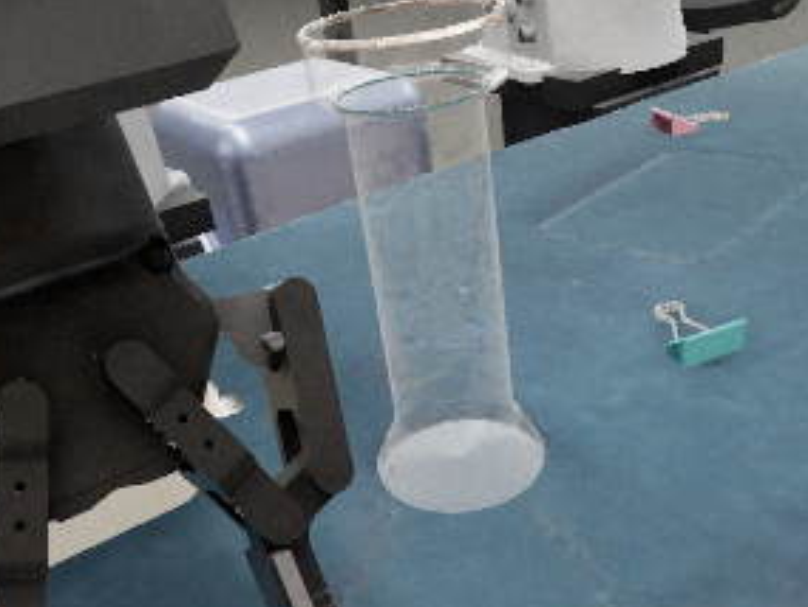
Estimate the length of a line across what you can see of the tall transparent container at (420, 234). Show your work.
Real size ≈ 17.6 cm
Edge pixels: (402, 0), (442, 509)
Apparent size = sqrt((442 - 402)^2 + (509 - 0)^2) = 511 px
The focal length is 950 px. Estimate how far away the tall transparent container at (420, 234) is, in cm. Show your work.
Distance = focal length * real size / apparent size = 950 * 17.6 / 511 = 32.7 cm
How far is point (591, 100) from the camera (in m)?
0.796
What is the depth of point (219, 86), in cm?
91.4
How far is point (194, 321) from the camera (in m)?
0.243
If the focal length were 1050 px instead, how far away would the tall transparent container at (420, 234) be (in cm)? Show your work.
Distance = focal length * real size / apparent size = 1050 * 17.6 / 511 = 36.2 cm
